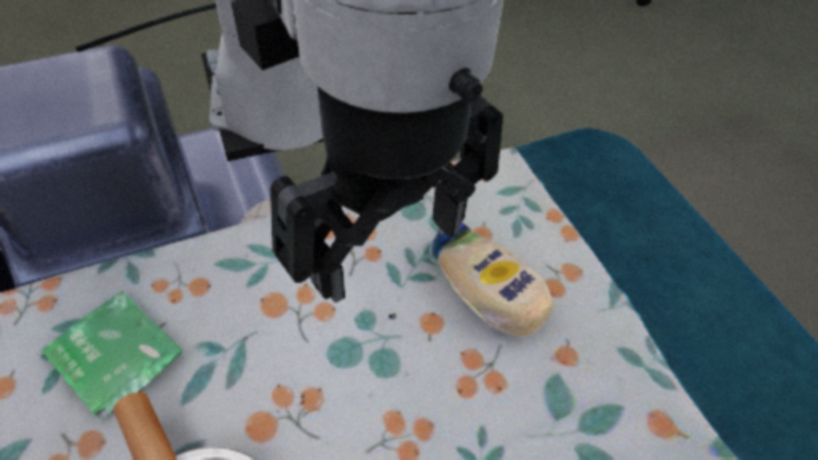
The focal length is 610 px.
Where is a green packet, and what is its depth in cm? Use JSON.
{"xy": [125, 363], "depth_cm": 54.9}
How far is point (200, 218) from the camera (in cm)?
85.9
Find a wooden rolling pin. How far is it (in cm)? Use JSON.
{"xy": [149, 440], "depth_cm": 45.0}
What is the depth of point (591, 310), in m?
0.619
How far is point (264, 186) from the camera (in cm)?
115.0
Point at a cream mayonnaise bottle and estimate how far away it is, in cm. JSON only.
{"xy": [484, 277], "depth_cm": 59.1}
